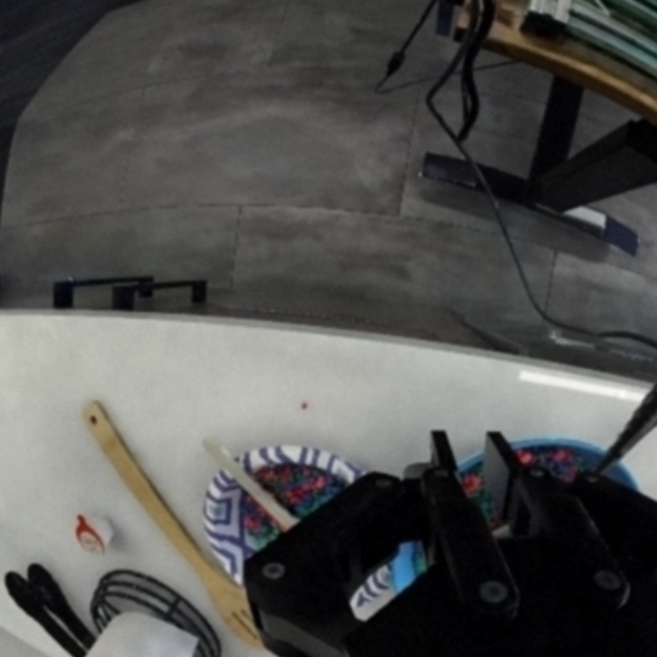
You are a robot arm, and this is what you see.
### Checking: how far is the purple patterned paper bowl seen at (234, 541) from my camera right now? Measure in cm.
27.5cm

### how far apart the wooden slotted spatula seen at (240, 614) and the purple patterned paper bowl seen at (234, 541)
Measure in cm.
11.0cm

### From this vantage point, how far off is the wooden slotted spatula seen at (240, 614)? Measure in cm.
30.6cm

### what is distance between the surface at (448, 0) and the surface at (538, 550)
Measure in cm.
51.3cm

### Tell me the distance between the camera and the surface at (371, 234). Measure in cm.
110.1cm

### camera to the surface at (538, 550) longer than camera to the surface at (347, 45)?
nope

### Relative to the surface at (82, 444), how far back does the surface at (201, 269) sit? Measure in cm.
87.9cm

